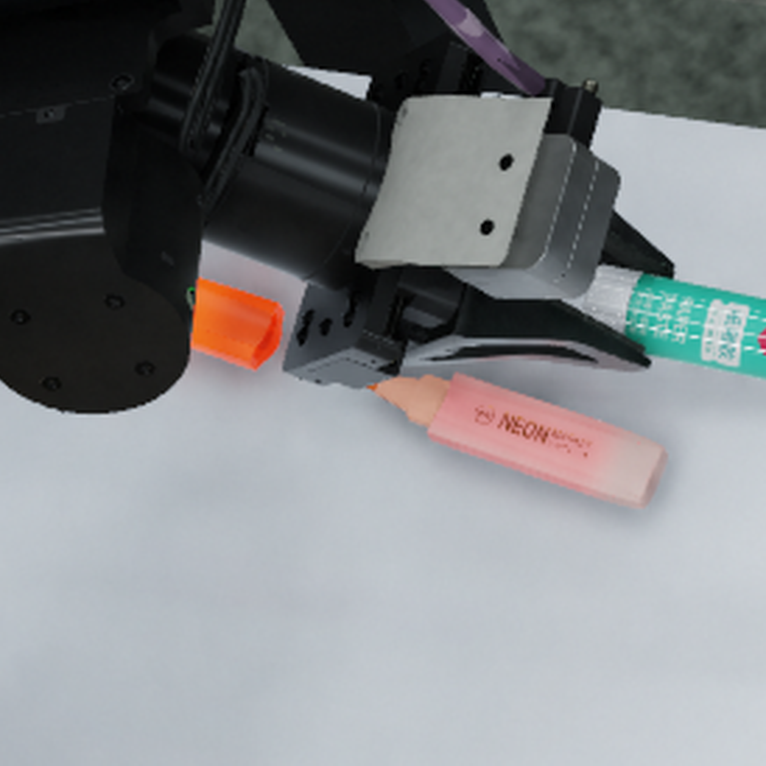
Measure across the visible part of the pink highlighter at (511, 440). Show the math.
Actual size ≈ 2.5 cm
Opposite edges: (503, 466), (526, 397)
Apparent size = √((526 - 503)² + (466 - 397)²) = 73 px
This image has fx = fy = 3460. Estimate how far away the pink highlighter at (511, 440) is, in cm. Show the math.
Depth = focal length · actual size / apparent size = 3460 · 2.5 / 73 = 118.5 cm
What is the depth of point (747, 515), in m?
1.152
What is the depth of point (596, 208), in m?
0.979
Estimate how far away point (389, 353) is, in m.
1.005
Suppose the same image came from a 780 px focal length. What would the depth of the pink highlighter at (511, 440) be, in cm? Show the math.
Depth = focal length · actual size / apparent size = 780 · 2.5 / 73 = 26.7 cm
